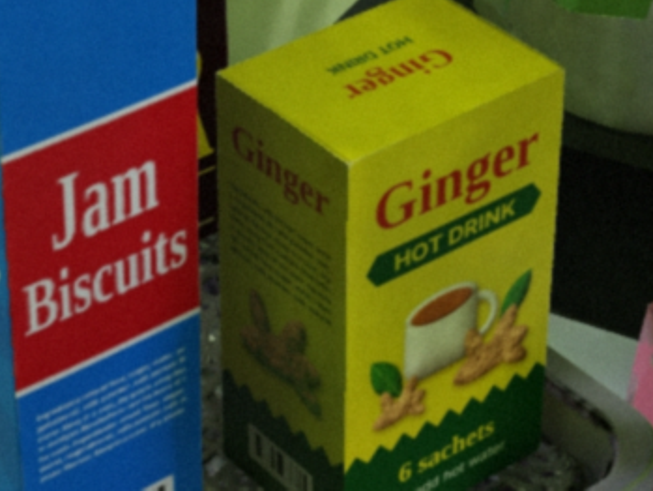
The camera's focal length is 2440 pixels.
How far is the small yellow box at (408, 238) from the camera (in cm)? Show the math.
Physical span: about 8.0 cm
Edge pixels: (219, 238), (553, 238)
Span in pixels = 553 - 219 = 334 px
Depth = focal length * physical span / span in pixels = 2440 * 8.0 / 334 = 58.4 cm
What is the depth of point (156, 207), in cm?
53.4
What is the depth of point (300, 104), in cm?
54.8
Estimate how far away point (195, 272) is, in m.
0.551
